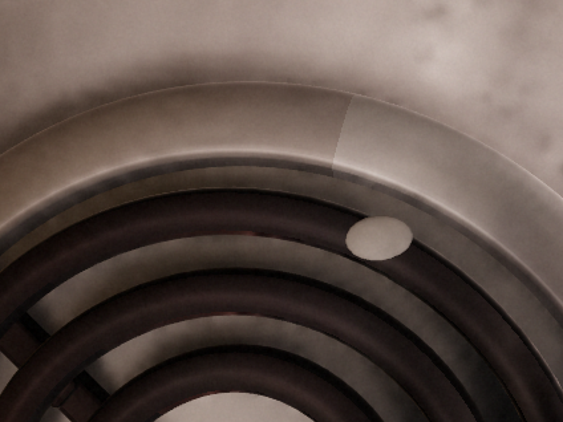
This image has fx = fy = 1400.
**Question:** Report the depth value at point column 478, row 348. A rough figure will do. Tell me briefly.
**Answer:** The camera is 18 centimeters from point column 478, row 348.

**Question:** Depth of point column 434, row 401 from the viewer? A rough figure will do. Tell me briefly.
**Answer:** It's about 19 centimeters away.

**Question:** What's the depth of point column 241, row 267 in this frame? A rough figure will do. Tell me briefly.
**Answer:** Depth: 19 centimeters.

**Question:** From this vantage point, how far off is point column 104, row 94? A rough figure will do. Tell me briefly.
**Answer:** Its depth is about 21 centimeters.

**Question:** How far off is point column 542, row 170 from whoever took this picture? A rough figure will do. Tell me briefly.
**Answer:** Maybe 20 centimeters.

